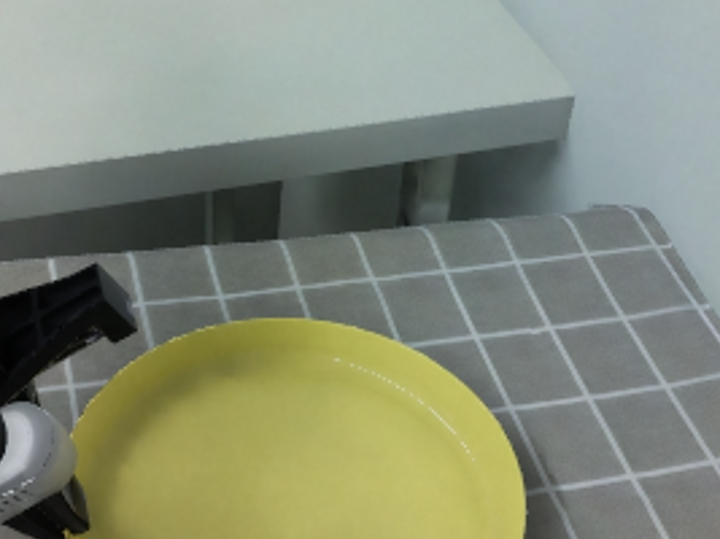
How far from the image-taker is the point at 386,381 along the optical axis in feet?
1.987

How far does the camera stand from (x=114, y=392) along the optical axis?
0.568m

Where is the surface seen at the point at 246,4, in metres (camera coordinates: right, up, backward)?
(-0.075, 0.175, -0.880)

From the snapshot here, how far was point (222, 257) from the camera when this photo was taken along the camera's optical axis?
0.680 metres

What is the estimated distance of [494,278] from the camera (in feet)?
2.261

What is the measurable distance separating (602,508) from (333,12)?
42.3 cm

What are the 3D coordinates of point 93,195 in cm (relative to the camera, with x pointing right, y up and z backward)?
(-14.9, 4.1, -75.0)

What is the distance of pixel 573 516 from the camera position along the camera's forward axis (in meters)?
0.577

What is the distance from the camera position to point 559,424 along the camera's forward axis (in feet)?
2.025

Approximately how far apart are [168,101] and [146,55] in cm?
5.1

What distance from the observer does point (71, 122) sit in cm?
76.0

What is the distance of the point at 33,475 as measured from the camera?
1.233ft
